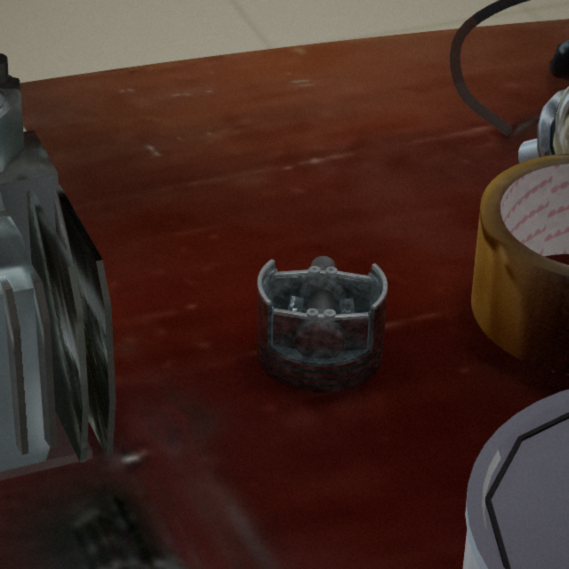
1. How far into the scene is pixel column 527, row 560, counting from the camera? A rough figure will do.
Roughly 47 cm.
2. When you look at this photo, can you tell me which of the two, the silver metal piston at column 347, row 319 or the white tin at column 558, row 420, is positioned farther away from the camera that took it?
The silver metal piston.
3. Could you estimate how far pixel column 266, row 341 is from the camera? A rough figure will do.
Roughly 70 cm.
4. How far away does pixel column 109, row 371 sit from the point where this was shot? A rough figure will do.
Roughly 63 cm.
